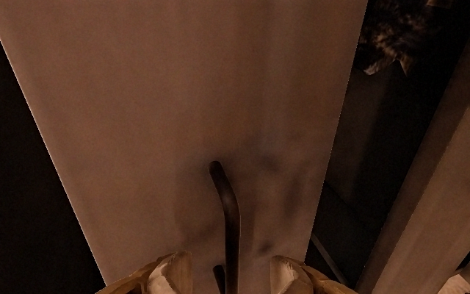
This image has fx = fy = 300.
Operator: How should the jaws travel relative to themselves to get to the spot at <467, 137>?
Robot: In the tool frame, the spot at <467, 137> is offset from the fingertips by 167 millimeters to the right, 79 millimeters up and 45 millimeters forward.
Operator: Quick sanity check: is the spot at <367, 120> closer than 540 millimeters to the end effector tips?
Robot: yes
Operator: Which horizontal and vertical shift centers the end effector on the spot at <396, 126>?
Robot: To center the spot at <396, 126> on the tool axis, the gripper moves 211 millimeters to the right and 108 millimeters up.
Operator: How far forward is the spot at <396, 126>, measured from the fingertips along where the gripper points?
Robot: To be level with the spot at <396, 126>, the gripper must still advance 218 millimeters.
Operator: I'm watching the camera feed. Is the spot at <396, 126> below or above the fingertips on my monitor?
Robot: In the frame, the spot at <396, 126> is above the fingertips.
